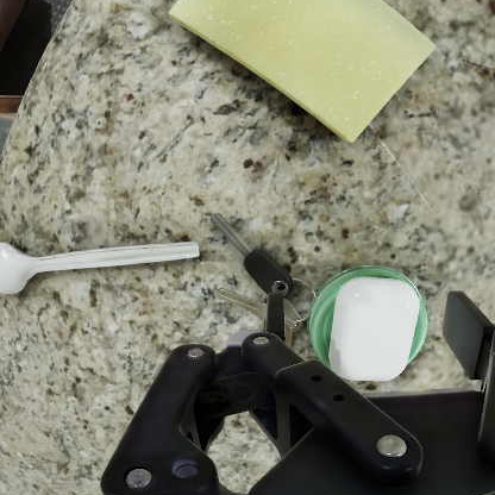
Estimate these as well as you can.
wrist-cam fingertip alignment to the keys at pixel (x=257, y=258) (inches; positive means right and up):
-2.0, 0.2
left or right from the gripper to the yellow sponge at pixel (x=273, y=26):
left
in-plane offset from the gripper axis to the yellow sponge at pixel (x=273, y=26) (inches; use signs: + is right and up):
-1.6, 4.9
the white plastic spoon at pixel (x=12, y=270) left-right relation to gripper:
left
